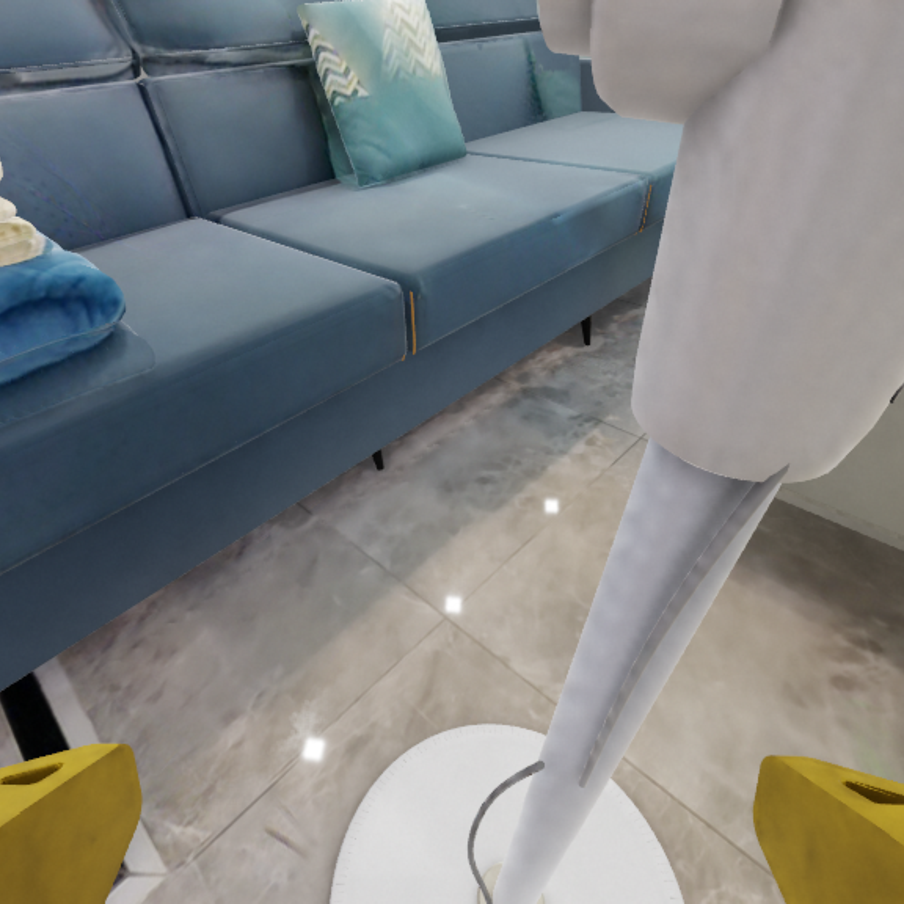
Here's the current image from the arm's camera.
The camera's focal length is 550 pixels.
(1) How far does the point at [896, 335] sit from the gripper fingertips (meters)? Number only.
Solution: 0.122
(2) Does the point at [782, 427] lie on the left-hand or right-hand side of the gripper?
Solution: right
(3) Is the fingertip distance to the point at [719, 382] shorter than 0.043 m?
Solution: No
(4) in the cam frame, jaws up or down toward the point at [782, 427]
Solution: up
